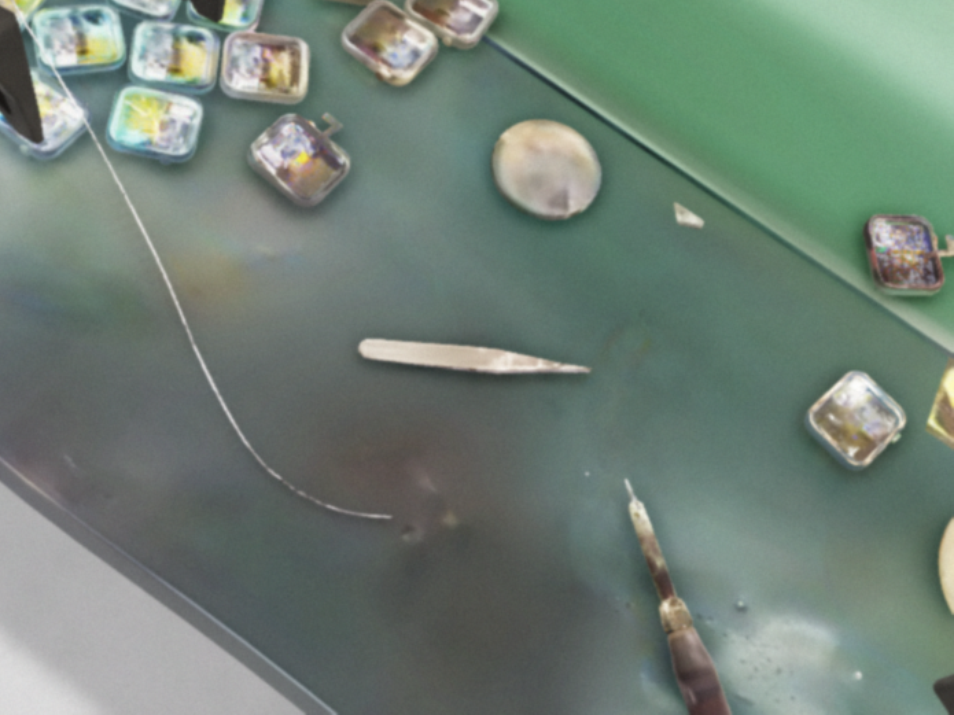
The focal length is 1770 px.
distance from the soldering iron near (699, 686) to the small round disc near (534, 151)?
around 27.6 centimetres

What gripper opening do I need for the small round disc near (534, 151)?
around 5.6 centimetres

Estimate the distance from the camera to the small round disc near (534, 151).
around 89.7 centimetres

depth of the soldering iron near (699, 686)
around 76.4 centimetres

